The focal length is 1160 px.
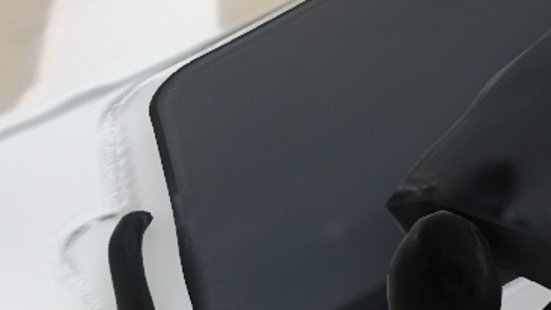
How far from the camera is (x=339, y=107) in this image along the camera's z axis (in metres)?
0.749

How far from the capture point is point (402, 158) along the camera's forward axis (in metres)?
0.680

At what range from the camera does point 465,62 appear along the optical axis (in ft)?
2.380

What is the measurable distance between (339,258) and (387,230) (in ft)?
0.100

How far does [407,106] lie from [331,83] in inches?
2.99

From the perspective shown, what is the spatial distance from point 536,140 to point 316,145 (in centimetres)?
18.1

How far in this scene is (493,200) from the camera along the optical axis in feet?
1.826

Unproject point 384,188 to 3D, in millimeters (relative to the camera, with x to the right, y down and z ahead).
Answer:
(63, 20, 666)

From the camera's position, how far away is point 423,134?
68.9cm

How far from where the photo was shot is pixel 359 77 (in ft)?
2.515

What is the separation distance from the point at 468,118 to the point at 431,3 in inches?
7.79

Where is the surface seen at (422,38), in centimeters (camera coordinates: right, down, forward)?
(9.8, -7.8, 77.0)

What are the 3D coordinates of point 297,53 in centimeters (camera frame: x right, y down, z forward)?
(1.6, -7.3, 82.9)

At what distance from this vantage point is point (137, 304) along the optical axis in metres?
0.717

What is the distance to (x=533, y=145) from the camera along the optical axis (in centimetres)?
57.8

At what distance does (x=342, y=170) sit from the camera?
0.694 m

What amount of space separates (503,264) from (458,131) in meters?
0.076
